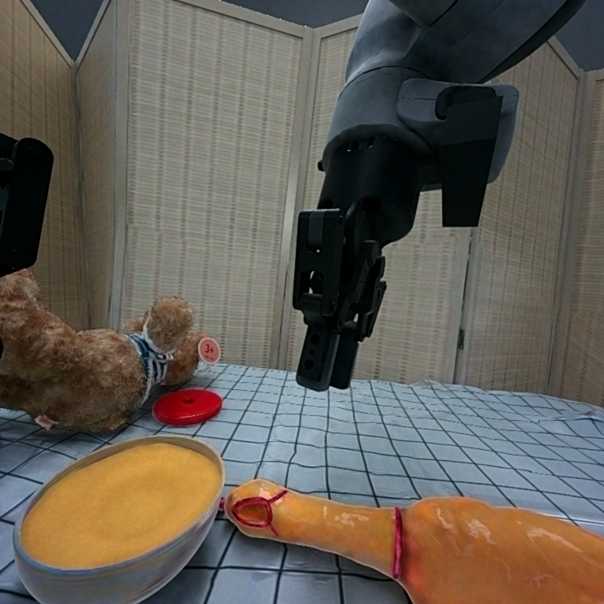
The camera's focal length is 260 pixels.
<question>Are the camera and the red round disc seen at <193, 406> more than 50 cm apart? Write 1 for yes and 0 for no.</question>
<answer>0</answer>
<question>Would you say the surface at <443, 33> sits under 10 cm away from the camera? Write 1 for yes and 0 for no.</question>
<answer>0</answer>
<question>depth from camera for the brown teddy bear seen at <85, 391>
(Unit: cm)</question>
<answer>28.7</answer>
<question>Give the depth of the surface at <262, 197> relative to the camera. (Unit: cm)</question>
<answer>77.2</answer>
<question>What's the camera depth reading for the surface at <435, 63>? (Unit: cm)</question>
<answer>17.8</answer>
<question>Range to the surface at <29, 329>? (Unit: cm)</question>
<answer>25.1</answer>
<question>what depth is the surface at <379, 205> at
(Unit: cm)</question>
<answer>17.6</answer>
